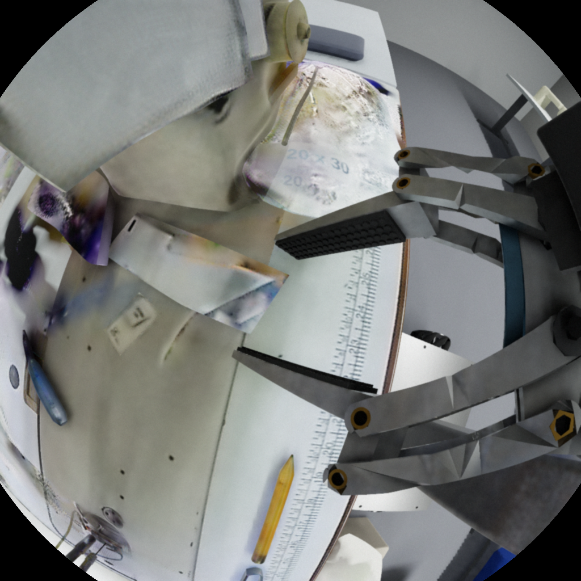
Measured from the camera, the orange pencil located at (258, 552) is 0.105m away.
Measured from the camera, the spot at pixel (429, 331) is 0.791m away.
Measured from the camera, the dark blue-grey slab located at (354, 46) is 0.262m away.
Measured from the camera, the spot at pixel (531, 277) is 0.037m away.
Measured from the camera, the white paper card located at (215, 267) is 0.162m away.
Measured from the camera, the spot at pixel (200, 495) is 0.123m away.
Judging by eye, the spot at pixel (76, 230) is 0.136m from the camera.
